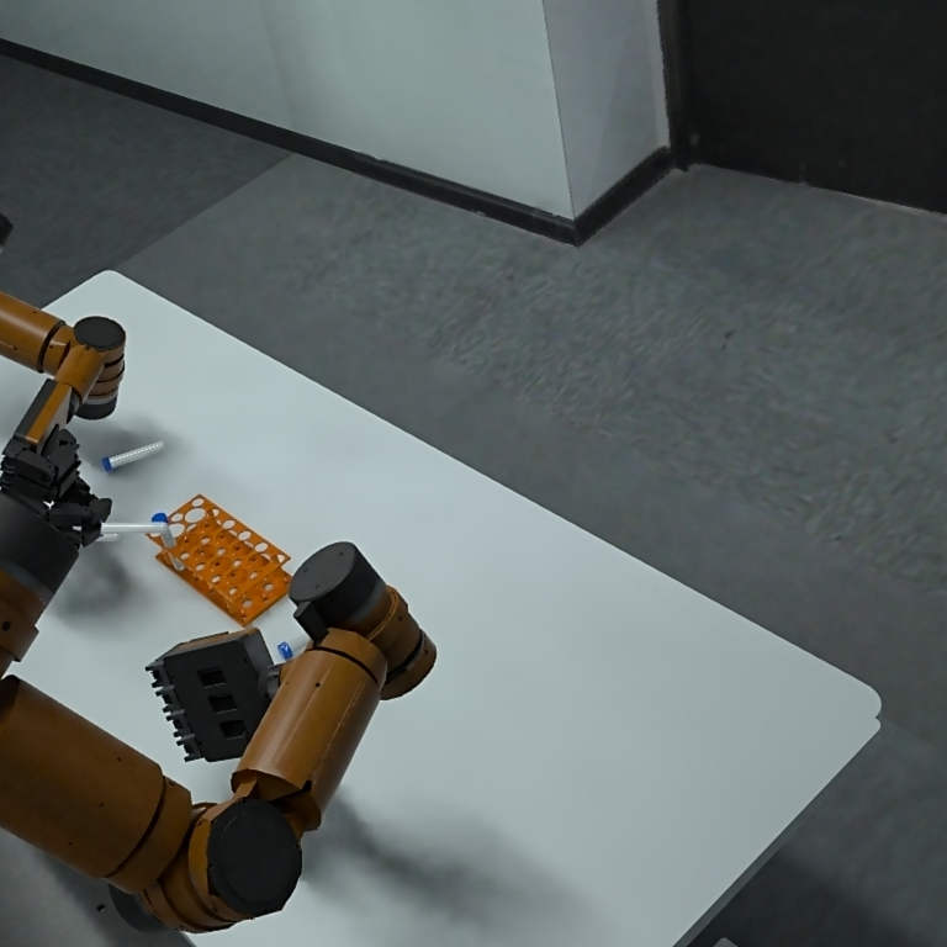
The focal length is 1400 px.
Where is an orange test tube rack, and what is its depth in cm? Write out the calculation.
Pixel: (271, 573)
Edge pixels: (195, 590), (246, 525)
Size in the image = √((246 - 195)² + (590 - 525)²) = 83 px
True size ≈ 11.2 cm
Depth = focal length × true size / size in the image = 1400 × 11.2 / 83 = 188.9 cm
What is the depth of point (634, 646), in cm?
165.6
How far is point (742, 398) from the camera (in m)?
3.04
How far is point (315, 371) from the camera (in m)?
3.48
